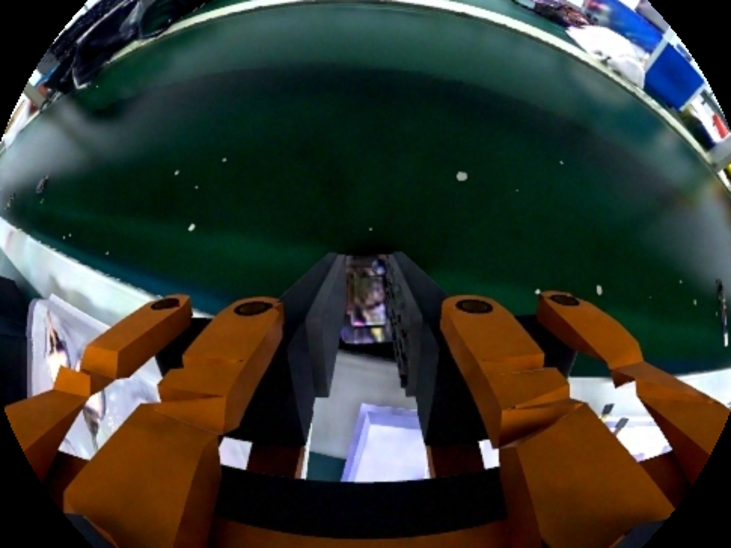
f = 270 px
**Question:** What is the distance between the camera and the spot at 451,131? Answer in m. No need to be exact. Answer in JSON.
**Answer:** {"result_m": 0.15}

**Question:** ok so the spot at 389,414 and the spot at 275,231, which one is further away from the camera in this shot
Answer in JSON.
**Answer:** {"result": "spot at 275,231"}

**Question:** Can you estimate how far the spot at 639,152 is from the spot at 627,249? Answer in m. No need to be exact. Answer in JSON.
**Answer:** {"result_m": 0.15}

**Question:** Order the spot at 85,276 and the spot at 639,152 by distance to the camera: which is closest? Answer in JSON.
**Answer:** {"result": "spot at 85,276"}

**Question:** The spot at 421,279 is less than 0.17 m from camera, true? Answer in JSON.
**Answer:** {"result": true}

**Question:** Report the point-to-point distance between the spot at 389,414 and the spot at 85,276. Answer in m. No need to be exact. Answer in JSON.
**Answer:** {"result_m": 0.23}

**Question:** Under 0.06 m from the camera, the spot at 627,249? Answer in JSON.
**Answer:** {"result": false}

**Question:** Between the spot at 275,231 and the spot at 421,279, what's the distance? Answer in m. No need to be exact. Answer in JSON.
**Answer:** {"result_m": 0.09}

